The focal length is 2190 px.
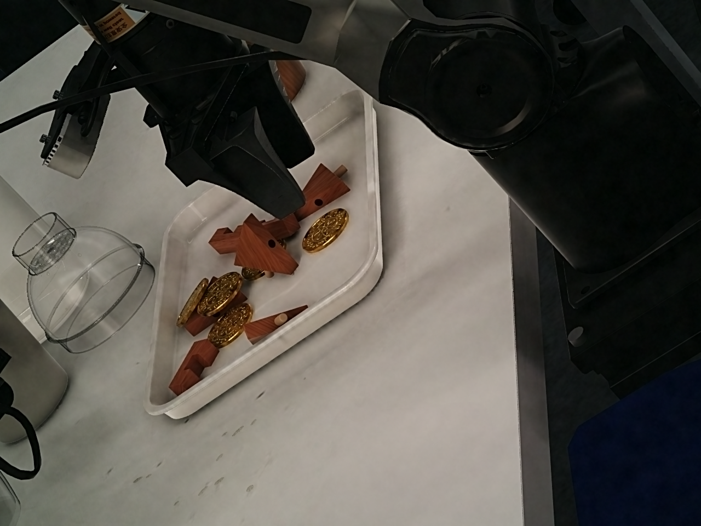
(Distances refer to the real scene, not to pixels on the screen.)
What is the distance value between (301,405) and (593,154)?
276mm

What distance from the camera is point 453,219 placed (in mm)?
1232

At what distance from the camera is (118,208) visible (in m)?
1.593

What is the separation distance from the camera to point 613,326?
1012 millimetres

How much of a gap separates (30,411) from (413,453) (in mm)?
396

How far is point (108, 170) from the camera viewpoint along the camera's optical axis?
1.665 meters

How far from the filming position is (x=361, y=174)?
134.8cm

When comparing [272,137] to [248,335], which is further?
[272,137]

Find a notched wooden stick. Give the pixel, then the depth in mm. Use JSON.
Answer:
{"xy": [184, 381], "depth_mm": 1282}

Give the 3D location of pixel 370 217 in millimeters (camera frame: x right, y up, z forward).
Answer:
(12, 26, 1260)

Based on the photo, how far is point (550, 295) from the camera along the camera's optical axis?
260.6 centimetres

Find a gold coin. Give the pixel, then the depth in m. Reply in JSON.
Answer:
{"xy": [237, 315], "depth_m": 1.318}

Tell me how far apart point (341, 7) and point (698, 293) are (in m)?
0.209

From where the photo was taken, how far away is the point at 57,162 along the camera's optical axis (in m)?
1.253

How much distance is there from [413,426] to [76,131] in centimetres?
29.1

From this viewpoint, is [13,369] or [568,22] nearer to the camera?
[13,369]

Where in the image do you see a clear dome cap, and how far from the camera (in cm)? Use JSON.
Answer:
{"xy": [90, 273], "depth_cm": 142.2}

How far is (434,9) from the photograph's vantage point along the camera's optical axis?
0.982 m

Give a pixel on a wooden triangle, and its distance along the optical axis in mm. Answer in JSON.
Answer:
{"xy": [256, 252], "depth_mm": 1314}

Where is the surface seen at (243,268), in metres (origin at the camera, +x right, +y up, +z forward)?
(-0.067, -0.003, 1.360)

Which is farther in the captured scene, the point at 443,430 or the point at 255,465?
the point at 255,465
